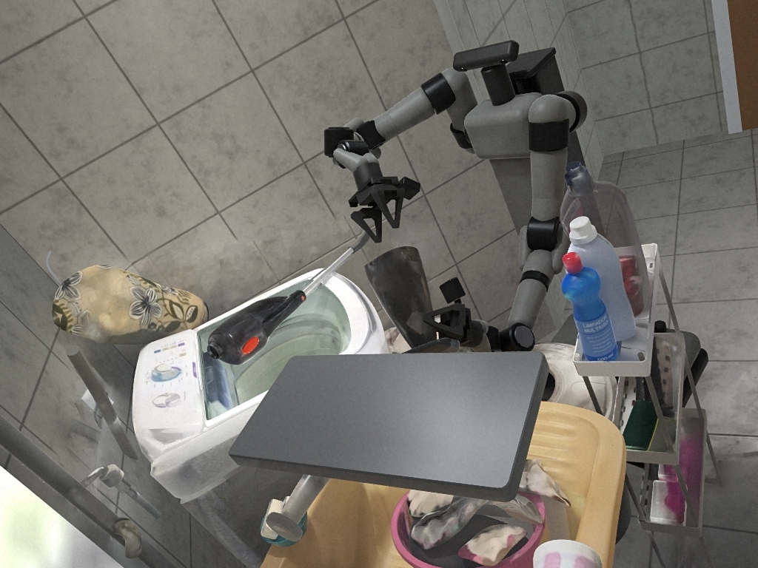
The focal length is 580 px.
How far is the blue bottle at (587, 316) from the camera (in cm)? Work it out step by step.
Real span ~ 5.8 cm
Opposite edges: (574, 320), (607, 312)
Span in the image = sqrt((607 - 574)**2 + (320 - 312)**2) = 34 px
Distance = focal length * real span / span in the image = 580 * 5.8 / 34 = 98.9 cm
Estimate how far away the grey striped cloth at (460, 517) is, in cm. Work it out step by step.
Real span ~ 20.2 cm
Opposite edges: (412, 528), (532, 502)
Span in the image = sqrt((532 - 412)**2 + (528 - 502)**2) = 123 px
Distance = focal length * real span / span in the image = 580 * 20.2 / 123 = 95.3 cm
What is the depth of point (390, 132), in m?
1.487
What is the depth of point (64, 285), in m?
1.528
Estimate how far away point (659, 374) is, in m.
1.295
